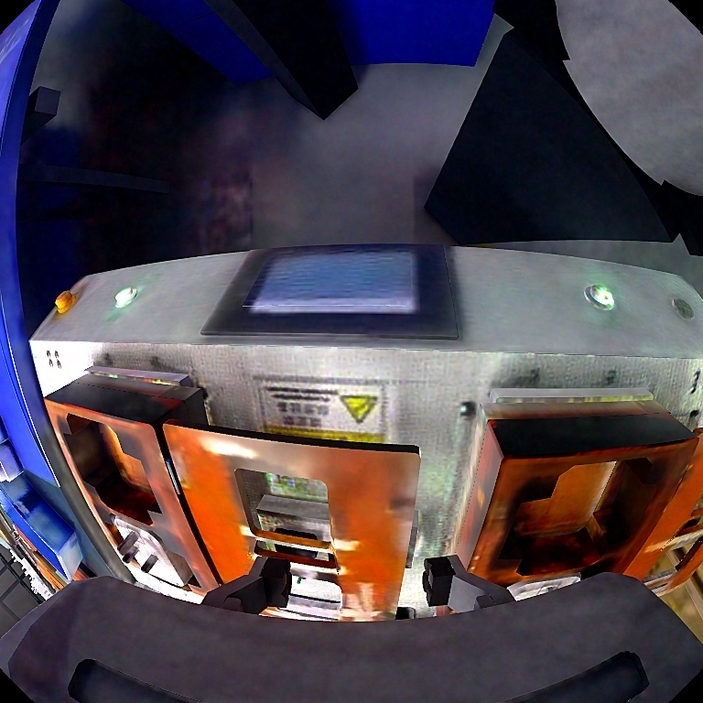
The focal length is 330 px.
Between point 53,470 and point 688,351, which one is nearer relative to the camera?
point 688,351

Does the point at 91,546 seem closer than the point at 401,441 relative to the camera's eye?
No

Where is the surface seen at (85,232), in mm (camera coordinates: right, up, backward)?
(-1106, 497, -975)

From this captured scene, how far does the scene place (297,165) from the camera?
2.651ft

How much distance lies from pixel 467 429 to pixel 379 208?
763 millimetres

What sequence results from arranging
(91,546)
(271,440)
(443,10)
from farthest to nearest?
(443,10) > (91,546) > (271,440)

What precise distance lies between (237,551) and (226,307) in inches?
6.49

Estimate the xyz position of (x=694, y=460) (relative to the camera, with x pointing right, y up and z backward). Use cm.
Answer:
(20.0, -6.4, -10.6)

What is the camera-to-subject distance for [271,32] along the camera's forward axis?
343mm

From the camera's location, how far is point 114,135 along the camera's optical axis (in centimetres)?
83.3

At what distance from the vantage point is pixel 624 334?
0.167 m

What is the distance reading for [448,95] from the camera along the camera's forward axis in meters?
0.680

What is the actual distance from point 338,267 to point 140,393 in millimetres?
163

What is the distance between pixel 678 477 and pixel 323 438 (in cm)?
22.6

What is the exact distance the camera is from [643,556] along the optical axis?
0.131m

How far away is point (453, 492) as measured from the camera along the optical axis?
0.667ft

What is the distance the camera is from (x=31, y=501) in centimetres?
28.6

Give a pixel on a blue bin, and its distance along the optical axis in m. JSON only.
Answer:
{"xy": [37, 525], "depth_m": 0.264}
